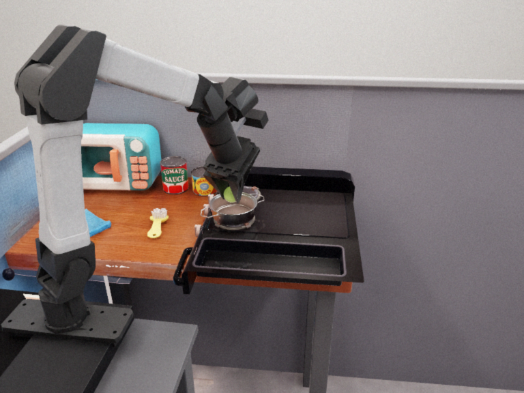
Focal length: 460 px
- From the camera, how far is the silver pot in millimeters? Return JSON.
- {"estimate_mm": 920}
- How wide does the hand have to open to take the tomato sauce can at (180, 180) in millimeters? Return JSON.
- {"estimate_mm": 66}
- Along its longest axis, how long is the tomato sauce can at (180, 180) in millimeters? Return JSON.
- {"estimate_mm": 103}
